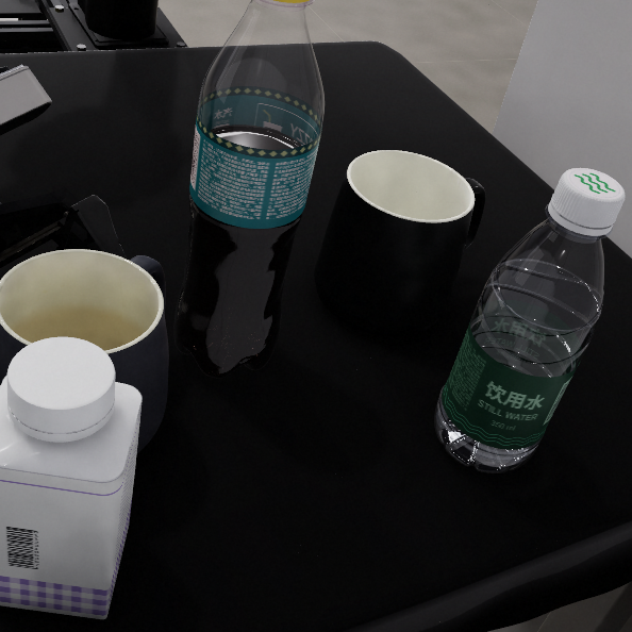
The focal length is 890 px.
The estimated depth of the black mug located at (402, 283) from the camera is 553 mm.
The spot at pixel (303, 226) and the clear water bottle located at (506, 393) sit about 252 mm from each other.
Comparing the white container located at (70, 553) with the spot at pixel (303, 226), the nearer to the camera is the white container located at (70, 553).
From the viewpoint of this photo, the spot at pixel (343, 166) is 741 mm away.
